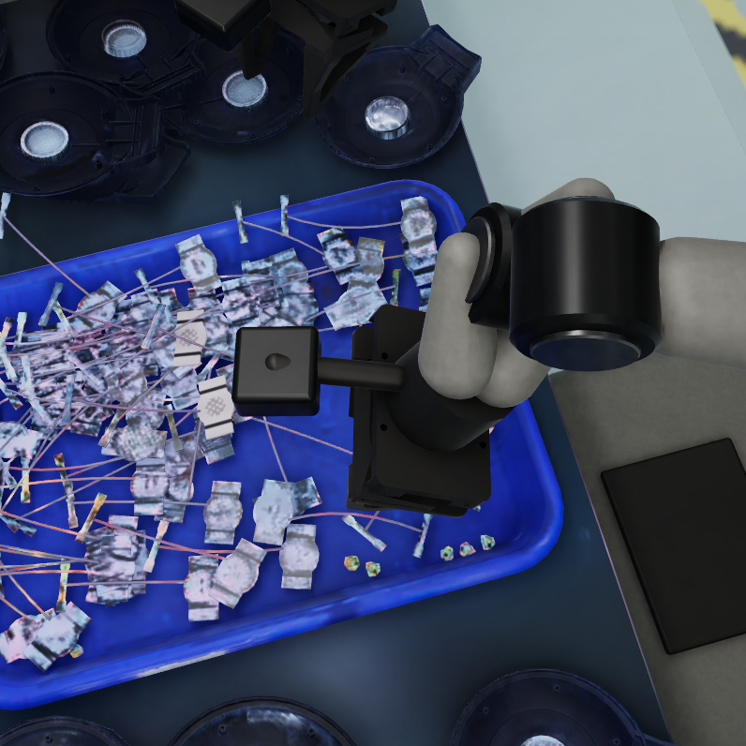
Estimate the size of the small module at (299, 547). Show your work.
Actual span ≈ 4.0 cm
Endpoints: (299, 524), (299, 589)
Apparent span = 589 - 524 = 65 px
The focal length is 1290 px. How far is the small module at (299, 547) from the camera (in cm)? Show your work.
Distance = focal length × actual span / apparent span = 1290 × 4.0 / 65 = 79.4 cm
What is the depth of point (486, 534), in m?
0.799
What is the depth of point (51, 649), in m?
0.760
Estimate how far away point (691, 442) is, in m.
1.394
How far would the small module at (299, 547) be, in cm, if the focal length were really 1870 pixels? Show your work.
Distance = focal length × actual span / apparent span = 1870 × 4.0 / 65 = 115.1 cm
